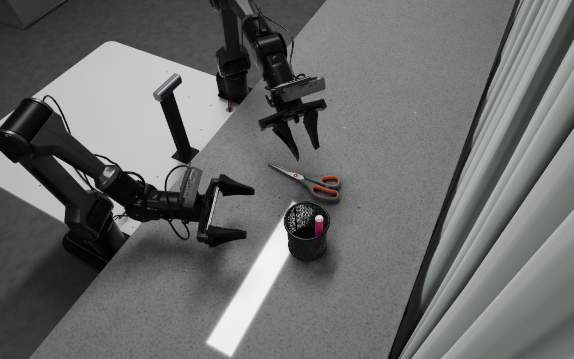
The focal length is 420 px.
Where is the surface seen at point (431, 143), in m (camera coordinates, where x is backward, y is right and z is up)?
(-1.087, 0.372, 0.093)

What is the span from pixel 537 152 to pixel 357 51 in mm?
1074

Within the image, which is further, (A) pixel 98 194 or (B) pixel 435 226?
(B) pixel 435 226

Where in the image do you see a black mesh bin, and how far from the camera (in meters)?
(306, 243), 0.836 meters

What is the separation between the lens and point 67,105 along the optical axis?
1404 mm

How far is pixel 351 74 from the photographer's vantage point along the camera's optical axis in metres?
1.27

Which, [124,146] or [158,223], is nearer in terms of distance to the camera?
[158,223]

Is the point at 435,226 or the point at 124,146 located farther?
the point at 435,226

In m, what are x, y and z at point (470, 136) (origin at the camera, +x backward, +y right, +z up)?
(-1.359, 0.591, 0.138)

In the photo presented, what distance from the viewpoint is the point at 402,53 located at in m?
1.32

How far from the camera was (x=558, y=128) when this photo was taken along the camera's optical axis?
30.3cm

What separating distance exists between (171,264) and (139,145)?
507mm

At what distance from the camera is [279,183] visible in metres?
1.03

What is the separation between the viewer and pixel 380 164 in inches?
41.43

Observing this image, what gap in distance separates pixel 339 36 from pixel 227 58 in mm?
396

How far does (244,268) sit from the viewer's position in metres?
0.90

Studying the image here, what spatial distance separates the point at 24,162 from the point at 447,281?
77.1 cm

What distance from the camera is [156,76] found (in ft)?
4.86
